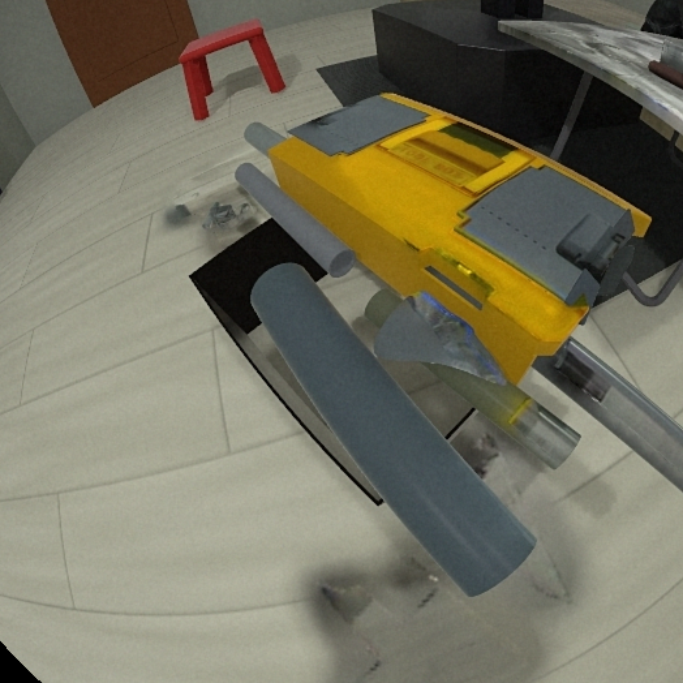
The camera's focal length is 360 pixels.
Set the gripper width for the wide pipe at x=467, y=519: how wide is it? 57 millimetres
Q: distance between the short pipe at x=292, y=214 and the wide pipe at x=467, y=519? 331 millimetres
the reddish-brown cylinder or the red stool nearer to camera The reddish-brown cylinder
